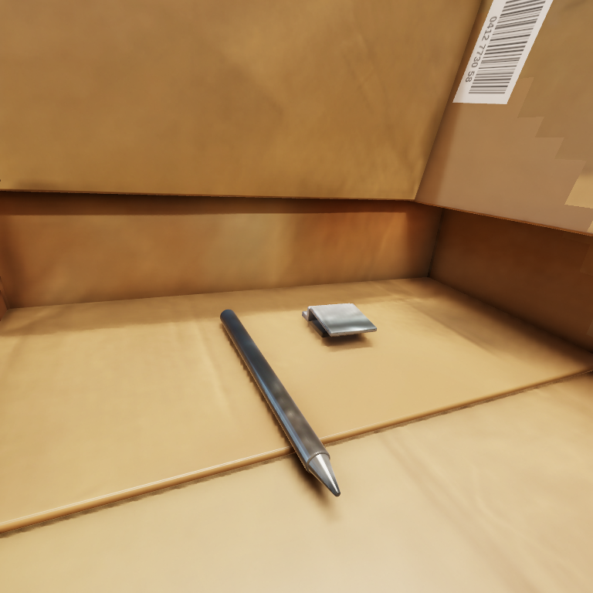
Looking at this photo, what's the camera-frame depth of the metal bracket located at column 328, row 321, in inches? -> 9.2 in
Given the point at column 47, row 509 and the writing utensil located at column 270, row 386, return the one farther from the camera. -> the writing utensil located at column 270, row 386
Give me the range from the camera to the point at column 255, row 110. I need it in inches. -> 10.0 in
